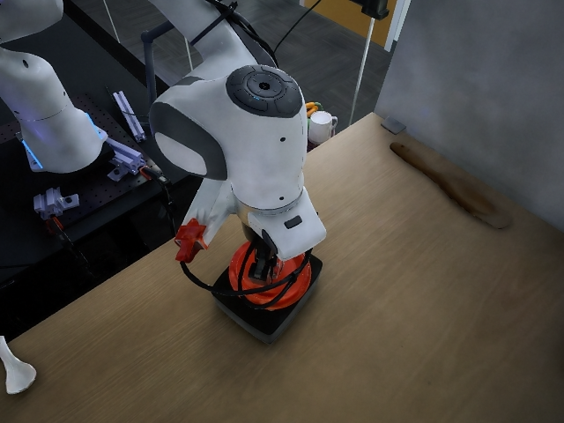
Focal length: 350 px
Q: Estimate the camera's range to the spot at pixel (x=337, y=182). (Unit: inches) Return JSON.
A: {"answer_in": 33.3}
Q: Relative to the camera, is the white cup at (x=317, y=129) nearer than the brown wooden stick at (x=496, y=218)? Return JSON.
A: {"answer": false}
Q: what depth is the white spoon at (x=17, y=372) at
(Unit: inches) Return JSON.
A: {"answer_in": 22.8}
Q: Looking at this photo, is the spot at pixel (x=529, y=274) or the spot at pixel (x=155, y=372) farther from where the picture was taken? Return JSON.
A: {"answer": "spot at pixel (x=529, y=274)"}
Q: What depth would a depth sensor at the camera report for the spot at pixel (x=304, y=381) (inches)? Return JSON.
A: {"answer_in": 23.0}
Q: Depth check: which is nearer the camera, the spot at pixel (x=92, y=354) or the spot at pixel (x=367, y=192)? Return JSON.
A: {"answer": "spot at pixel (x=92, y=354)"}
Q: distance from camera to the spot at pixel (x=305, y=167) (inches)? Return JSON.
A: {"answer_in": 34.4}
